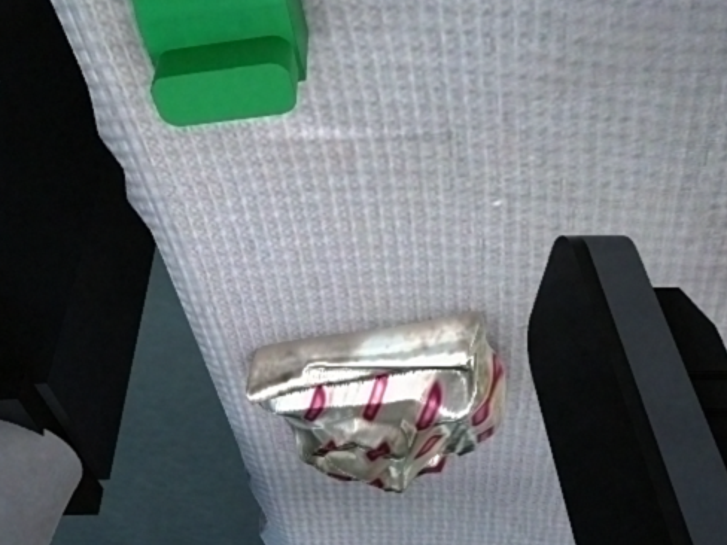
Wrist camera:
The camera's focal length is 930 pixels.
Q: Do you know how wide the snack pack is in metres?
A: About 0.141 m.
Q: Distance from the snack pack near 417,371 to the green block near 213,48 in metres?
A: About 0.274 m.
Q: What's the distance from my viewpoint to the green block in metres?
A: About 0.380 m.
